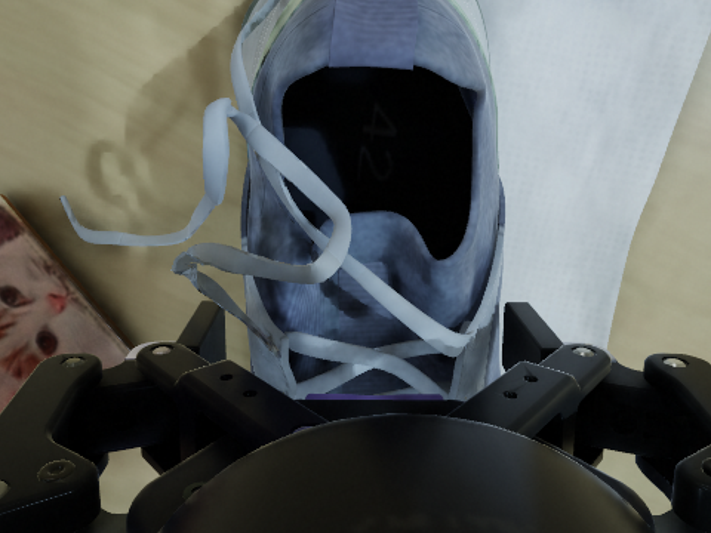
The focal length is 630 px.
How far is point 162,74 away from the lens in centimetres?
24.2

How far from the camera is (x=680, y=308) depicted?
27.6cm

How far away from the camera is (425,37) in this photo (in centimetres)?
13.2

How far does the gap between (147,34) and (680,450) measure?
0.221 m

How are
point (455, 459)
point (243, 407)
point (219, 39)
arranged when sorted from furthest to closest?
point (219, 39) > point (243, 407) > point (455, 459)

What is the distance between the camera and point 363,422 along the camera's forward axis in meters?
0.074

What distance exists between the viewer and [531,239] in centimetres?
26.3

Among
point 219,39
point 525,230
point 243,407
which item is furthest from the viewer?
point 525,230

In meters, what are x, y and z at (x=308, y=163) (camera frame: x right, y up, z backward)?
(-0.017, 0.036, -0.218)

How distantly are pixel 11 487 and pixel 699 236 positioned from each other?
0.860ft

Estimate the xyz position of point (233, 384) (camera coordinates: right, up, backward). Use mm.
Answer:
(-24, -23, -125)

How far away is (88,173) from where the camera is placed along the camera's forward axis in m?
0.252

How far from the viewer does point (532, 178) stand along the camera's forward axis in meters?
0.256

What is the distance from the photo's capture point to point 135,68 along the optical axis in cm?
24.1

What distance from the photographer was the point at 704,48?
24.5 centimetres

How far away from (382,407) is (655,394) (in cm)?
6.2

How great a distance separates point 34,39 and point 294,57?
0.155 meters

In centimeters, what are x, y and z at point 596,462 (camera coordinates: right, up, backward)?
(5.5, -4.5, -15.3)

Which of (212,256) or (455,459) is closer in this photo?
(455,459)

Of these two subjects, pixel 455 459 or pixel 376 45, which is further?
pixel 376 45

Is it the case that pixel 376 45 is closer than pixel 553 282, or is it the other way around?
pixel 376 45

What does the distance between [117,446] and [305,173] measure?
7.6 cm
